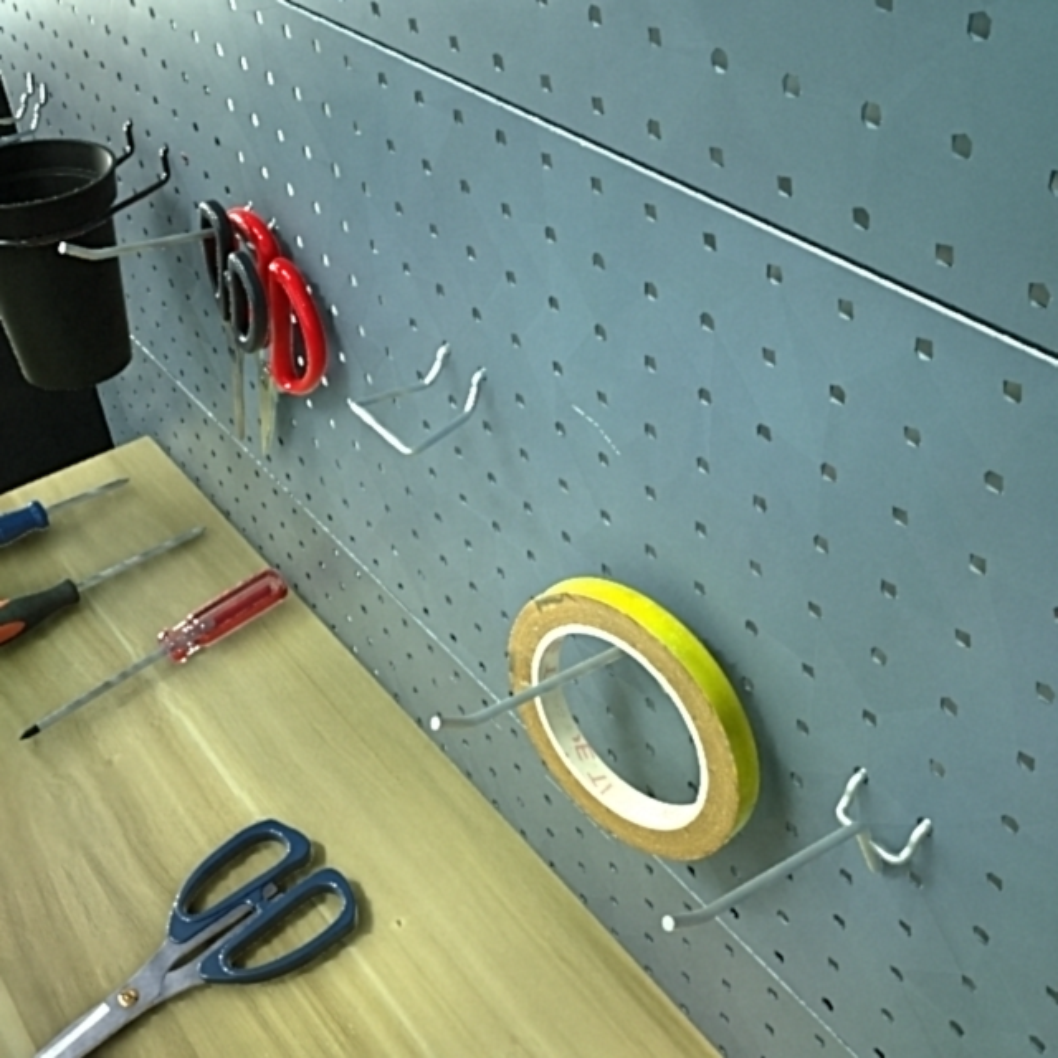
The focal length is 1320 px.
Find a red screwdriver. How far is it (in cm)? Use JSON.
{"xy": [223, 617], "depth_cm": 79.9}
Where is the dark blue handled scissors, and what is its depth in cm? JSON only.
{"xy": [106, 1020], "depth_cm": 60.2}
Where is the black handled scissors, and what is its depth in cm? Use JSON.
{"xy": [230, 293], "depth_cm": 61.4}
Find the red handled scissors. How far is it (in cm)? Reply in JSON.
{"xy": [278, 268], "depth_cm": 60.0}
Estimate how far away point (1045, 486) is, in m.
0.296
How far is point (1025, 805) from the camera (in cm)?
34.5
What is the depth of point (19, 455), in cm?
122.6
